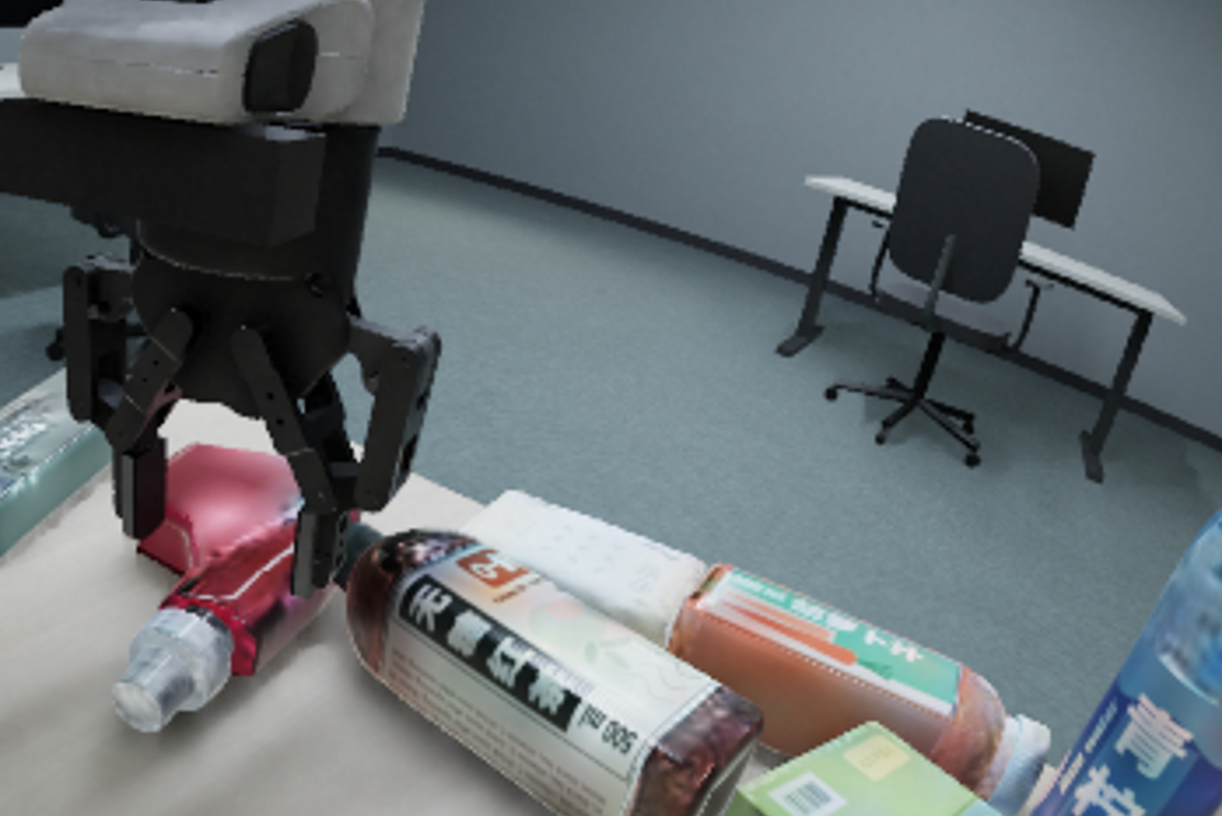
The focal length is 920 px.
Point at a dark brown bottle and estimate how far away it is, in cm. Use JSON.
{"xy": [600, 702], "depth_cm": 29.3}
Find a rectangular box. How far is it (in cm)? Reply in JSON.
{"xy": [19, 464], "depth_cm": 39.4}
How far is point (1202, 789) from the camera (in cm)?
25.7
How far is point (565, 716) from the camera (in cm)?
29.5
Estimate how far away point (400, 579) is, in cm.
33.8
